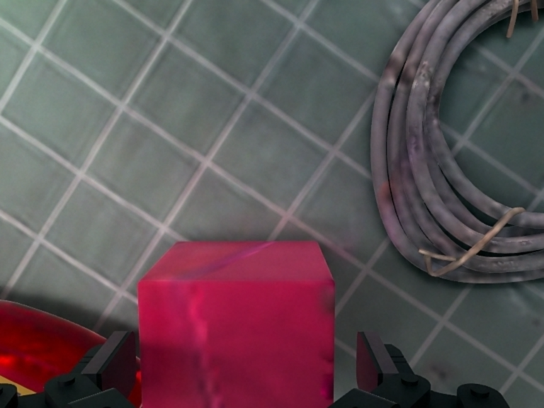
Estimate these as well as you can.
depth to the gray coiled power cord located at (408, 149): 0.228 meters
lens-to-pixel (6, 230) distance: 0.246 meters
pixel (144, 48) z distance from camera: 0.235 meters
pixel (195, 384) camera range: 0.181 meters
depth of pixel (270, 84): 0.236 meters
range to pixel (30, 210): 0.245 meters
depth of pixel (229, 74): 0.236 meters
